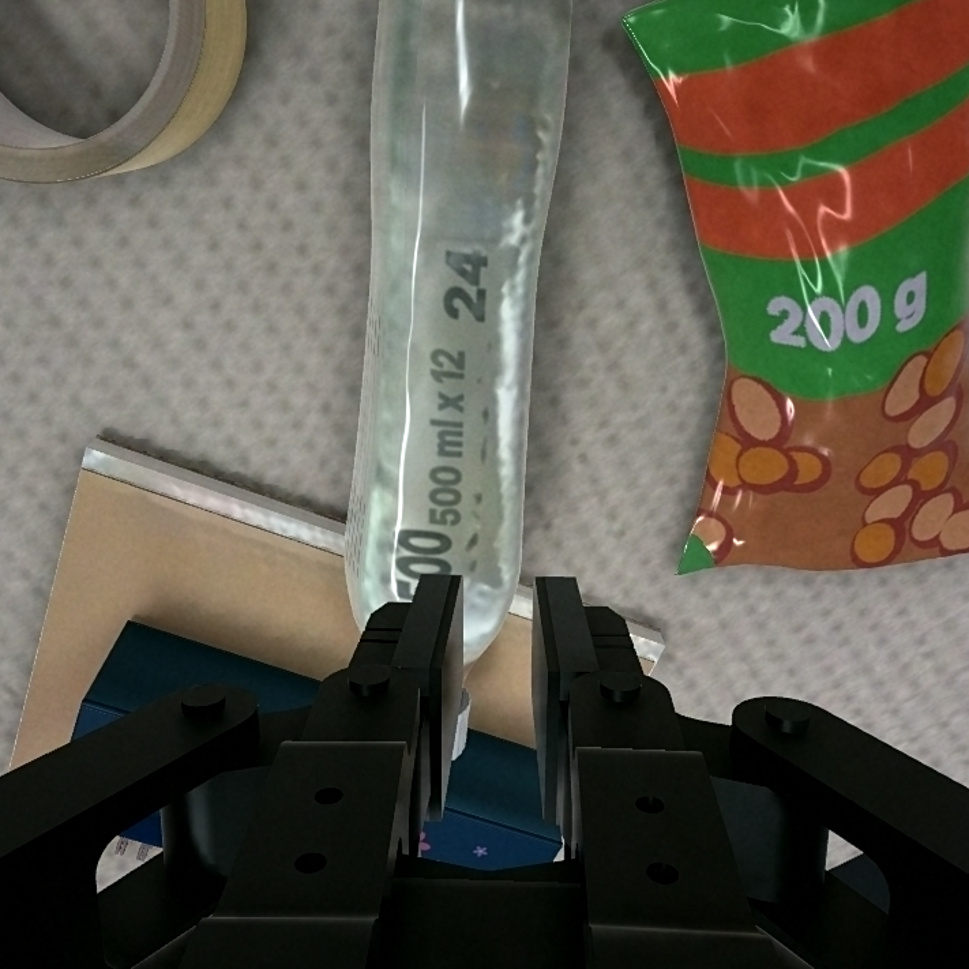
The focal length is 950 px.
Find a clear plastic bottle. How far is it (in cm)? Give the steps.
Pixel: (476, 280)
Opposite edges: (368, 306), (533, 320)
Size in the image = sqrt((533 - 368)**2 + (320 - 306)**2) = 166 px
Actual size ~ 4.7 cm
Depth = focal length * actual size / size in the image = 950 * 4.7 / 166 = 26.9 cm
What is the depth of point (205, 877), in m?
0.11
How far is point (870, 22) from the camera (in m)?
0.27
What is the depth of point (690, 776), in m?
0.09
